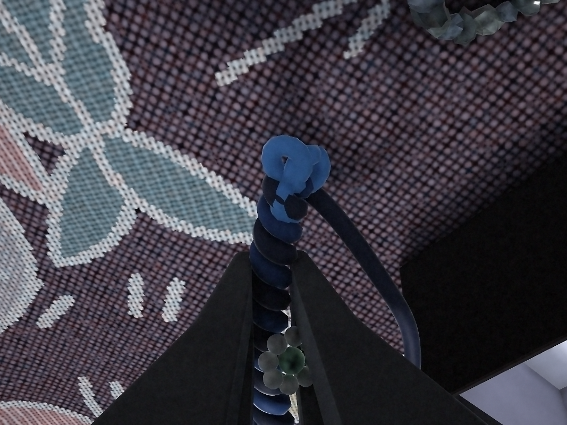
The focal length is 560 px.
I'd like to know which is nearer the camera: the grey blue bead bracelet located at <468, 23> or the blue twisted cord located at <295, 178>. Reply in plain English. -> Going with the blue twisted cord.
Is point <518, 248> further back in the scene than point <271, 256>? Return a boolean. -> True
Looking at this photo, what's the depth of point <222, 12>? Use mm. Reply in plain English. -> Roughly 159 millimetres.
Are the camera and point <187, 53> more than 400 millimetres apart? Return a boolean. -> False
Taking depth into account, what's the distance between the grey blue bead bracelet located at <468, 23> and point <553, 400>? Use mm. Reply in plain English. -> About 167 millimetres apart.
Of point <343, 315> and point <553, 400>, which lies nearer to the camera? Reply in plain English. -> Point <343, 315>, by the look of it.
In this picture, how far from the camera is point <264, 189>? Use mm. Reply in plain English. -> 104 millimetres.
